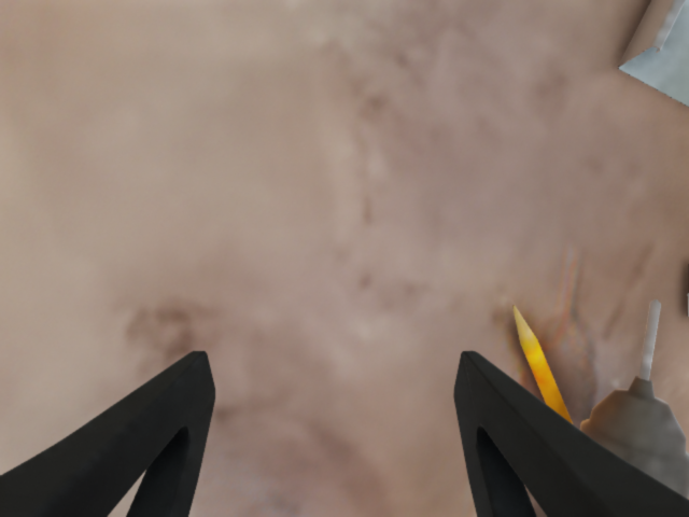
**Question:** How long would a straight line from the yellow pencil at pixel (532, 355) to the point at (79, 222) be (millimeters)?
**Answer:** 210 millimeters.

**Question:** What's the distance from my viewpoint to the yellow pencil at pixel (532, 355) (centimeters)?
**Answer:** 17 centimeters.

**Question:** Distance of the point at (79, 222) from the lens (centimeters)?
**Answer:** 17 centimeters.

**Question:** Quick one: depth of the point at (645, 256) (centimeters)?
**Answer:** 18 centimeters.

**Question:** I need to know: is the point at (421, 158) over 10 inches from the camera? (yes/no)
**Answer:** No.

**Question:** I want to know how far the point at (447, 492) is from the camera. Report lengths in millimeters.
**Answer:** 177 millimeters.

